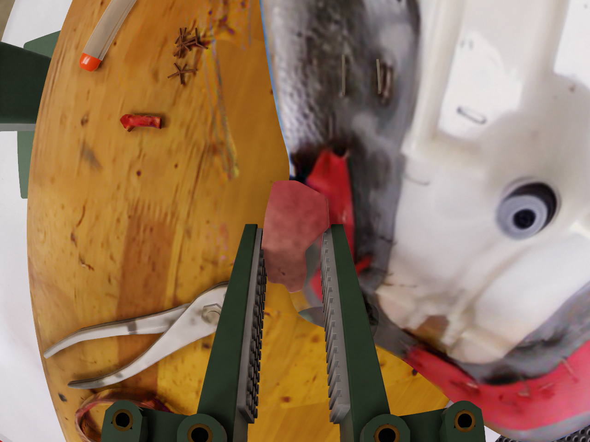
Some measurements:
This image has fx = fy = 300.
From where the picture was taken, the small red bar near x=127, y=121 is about 13.3 centimetres away.
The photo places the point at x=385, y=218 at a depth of 11.7 centimetres.
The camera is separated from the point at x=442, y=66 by 7.0 centimetres.
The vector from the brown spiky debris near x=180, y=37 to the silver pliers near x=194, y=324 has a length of 15.6 centimetres.
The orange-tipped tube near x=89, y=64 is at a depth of 11.9 centimetres.
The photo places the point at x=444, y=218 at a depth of 9.5 centimetres.
